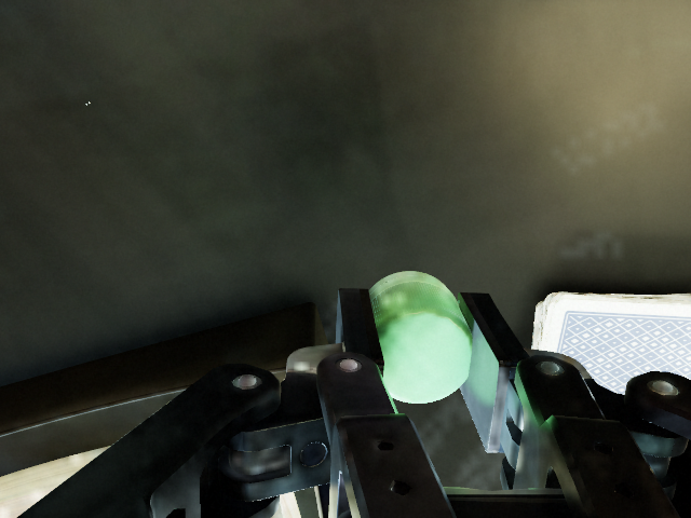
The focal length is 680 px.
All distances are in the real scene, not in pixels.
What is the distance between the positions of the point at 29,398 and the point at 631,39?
267 millimetres

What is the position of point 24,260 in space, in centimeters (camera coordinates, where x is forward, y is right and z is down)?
(26.3, -12.7, 0.1)

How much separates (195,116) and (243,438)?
16.3 cm

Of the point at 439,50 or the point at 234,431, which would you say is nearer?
the point at 234,431

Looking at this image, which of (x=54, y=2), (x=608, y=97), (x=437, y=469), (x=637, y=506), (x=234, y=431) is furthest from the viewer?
(x=437, y=469)

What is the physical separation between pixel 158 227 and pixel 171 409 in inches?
6.48

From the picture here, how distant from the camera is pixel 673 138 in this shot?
267 millimetres

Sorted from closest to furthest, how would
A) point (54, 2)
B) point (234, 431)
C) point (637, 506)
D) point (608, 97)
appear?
point (637, 506)
point (234, 431)
point (54, 2)
point (608, 97)

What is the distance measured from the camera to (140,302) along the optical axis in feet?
0.895

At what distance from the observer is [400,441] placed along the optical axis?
97 mm

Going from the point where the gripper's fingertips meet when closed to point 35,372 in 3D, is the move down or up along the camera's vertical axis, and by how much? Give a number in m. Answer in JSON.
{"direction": "down", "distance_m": 0.031}

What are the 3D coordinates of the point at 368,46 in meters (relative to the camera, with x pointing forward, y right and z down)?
(0.246, 0.008, -0.077)

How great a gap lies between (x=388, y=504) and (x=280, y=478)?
0.040 metres

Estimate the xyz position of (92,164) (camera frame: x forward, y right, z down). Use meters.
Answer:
(0.252, -0.095, -0.036)

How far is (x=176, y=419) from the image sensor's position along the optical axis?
10.6 cm

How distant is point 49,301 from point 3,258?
24mm

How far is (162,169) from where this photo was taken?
25.5 centimetres

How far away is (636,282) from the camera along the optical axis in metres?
0.287

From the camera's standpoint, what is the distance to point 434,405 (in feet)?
0.984

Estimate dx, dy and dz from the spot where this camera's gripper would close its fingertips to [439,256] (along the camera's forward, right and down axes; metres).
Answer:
(0.104, 0.022, -0.018)

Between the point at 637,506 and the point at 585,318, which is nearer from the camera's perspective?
the point at 637,506

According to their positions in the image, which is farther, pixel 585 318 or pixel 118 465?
pixel 585 318

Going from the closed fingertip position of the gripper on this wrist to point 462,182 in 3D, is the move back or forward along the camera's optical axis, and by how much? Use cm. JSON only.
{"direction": "forward", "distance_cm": 9.4}

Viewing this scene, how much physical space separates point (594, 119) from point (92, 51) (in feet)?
0.615

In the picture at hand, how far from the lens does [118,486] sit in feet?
0.297

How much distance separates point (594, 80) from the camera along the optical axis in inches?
10.10

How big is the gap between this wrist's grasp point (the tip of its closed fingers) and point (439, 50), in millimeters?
122
